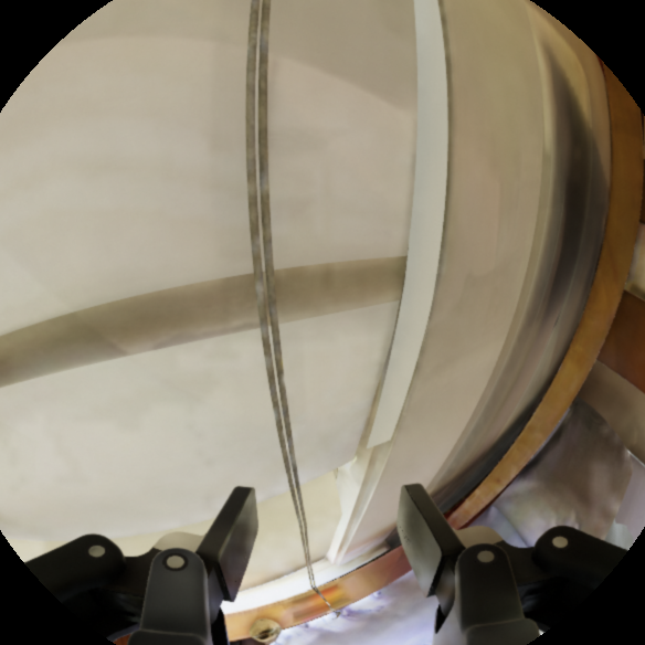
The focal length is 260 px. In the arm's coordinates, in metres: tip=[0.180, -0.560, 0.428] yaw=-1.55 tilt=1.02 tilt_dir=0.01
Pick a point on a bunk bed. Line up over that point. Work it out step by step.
Bunk bed: pixel (612, 334)
Going straight down, the gripper lands at: (316, 591)
Error right in the picture ≈ 0.338 m
Error up in the picture ≈ 0.108 m
Picture right, in the arm's axes = (cos(yaw), sin(yaw)) = (cos(-1.55), sin(-1.55)) = (0.021, -1.000)
Picture up, in the arm's axes = (-sin(yaw), cos(yaw)) = (1.000, 0.021)
Move = error right × picture right + error up × picture up = 0.338 × (0.021, -1.000) + 0.108 × (1.000, 0.021) = (0.115, -0.336) m
Target = tip + move = (0.180, -0.560) + (0.115, -0.336) = (0.295, -0.896) m
Length of the move = √(0.115² + (-0.336)²) = 0.355 m
Lined up before the move (within 0.02 m)? 0.355 ≥ 0.02, so no
